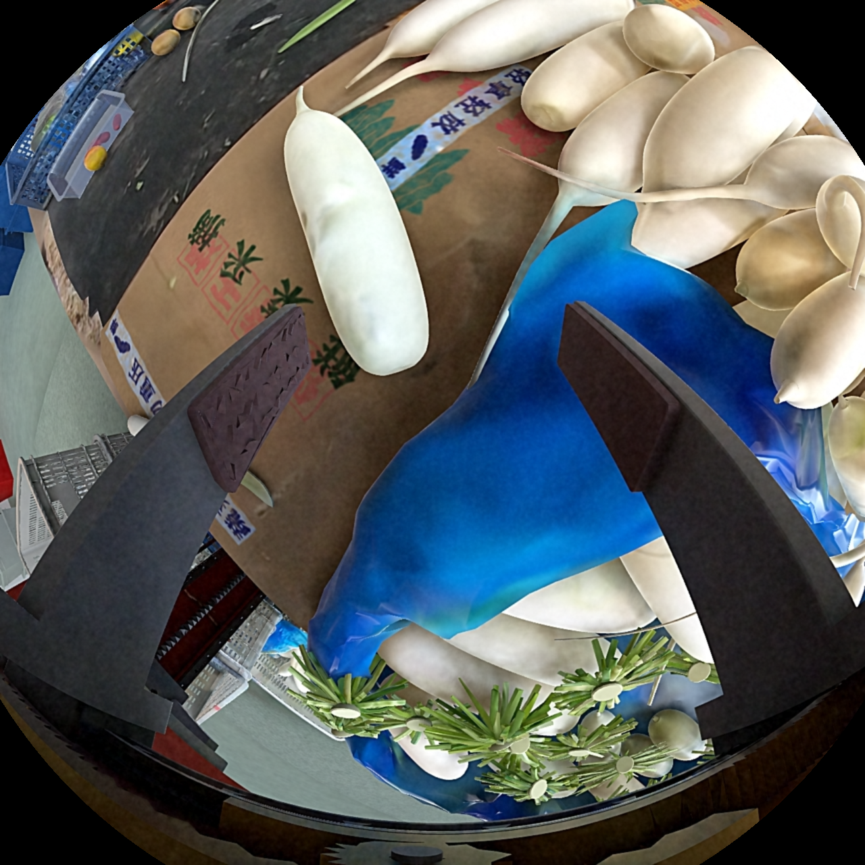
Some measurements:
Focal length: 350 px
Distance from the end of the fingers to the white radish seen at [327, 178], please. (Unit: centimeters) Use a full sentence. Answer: From the end effector fingertips to the white radish seen at [327, 178] it is 15.8 cm.
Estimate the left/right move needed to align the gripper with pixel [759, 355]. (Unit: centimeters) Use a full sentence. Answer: In the left-right direction, pixel [759, 355] is displaced from the claw by 19.4 cm right.
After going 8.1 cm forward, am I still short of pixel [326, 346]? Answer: yep
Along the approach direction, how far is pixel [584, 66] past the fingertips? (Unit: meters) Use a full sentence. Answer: Moving straight along its axis, the tool tip reaches the level of pixel [584, 66] after 0.171 m.
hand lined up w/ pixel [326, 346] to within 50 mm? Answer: nope
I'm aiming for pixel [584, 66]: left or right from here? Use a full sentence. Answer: To line up with pixel [584, 66], the gripper must shift right.
